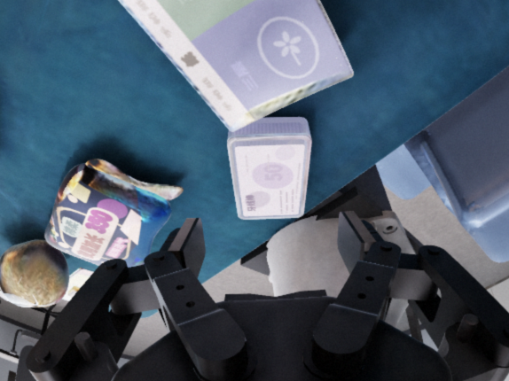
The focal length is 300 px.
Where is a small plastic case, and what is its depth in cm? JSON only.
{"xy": [259, 171], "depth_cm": 21.9}
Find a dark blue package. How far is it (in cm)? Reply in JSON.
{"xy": [105, 231], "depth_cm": 24.7}
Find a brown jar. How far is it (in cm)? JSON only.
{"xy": [32, 272], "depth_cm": 27.5}
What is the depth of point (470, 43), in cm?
15.7
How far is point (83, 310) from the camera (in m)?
0.077
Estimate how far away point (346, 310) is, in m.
0.068
